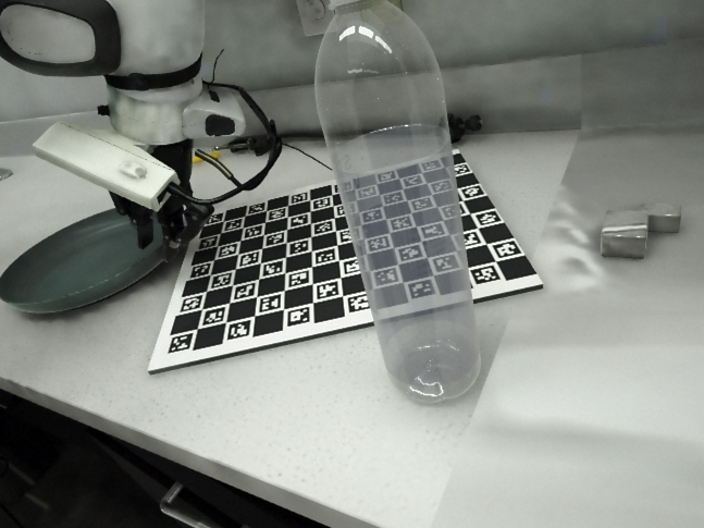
What's the spatial distance between the surface at (552,236) and the bottle at (392,196) (cm)? Format: JSON
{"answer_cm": 30.0}
How far back from the lens is the surface at (29,483) (cm)? Format: JSON
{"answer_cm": 156.0}
depth check: the bottle at (392,196) vs the shiny grey block at (631,234), which is farther
Format: JSON
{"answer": "shiny grey block"}
Range to the surface at (618,334) (cm)? Format: JSON
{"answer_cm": 40.0}
From the camera's point of view, which is nearer: the surface at (295,113) or the surface at (47,84)? Format: JSON
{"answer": "surface at (295,113)"}
The surface at (552,236) further away than the surface at (65,113)? Format: JSON
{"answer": false}
